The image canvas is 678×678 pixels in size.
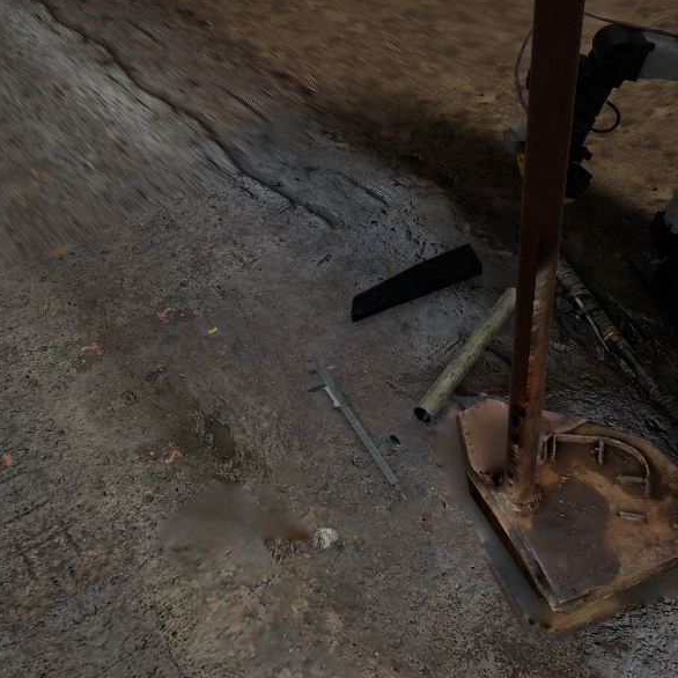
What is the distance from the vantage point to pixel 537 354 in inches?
39.99

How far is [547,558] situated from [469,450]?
205 millimetres

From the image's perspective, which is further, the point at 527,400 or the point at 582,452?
the point at 582,452

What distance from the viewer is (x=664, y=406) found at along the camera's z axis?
1.46 metres

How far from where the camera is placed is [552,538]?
1.20 metres

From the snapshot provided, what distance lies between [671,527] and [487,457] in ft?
0.89

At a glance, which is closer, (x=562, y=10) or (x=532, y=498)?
(x=562, y=10)

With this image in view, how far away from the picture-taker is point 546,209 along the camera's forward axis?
868 mm

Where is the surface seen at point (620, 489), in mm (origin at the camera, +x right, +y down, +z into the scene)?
(397, 213, 1231)

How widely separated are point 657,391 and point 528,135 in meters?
0.79

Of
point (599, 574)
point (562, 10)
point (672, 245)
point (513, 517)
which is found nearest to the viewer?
point (562, 10)

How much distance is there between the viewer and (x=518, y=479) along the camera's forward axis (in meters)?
1.19

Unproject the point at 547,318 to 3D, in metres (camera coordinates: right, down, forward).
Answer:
(0.234, -0.023, 0.981)

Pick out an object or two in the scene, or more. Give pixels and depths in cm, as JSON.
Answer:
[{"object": "pale speckled pipe", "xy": [483, 333], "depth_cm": 156.7}, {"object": "rusty brown base plate", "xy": [559, 486], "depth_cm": 125.0}, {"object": "long black block", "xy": [468, 264], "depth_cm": 171.7}, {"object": "dark wrapped pipe", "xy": [574, 285], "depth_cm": 166.3}, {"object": "silver vernier caliper", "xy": [373, 450], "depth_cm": 142.6}]

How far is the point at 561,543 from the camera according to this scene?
3.906 feet

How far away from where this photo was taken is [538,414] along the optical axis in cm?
110.1

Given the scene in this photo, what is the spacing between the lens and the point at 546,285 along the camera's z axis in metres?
0.94

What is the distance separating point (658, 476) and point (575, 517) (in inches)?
5.43
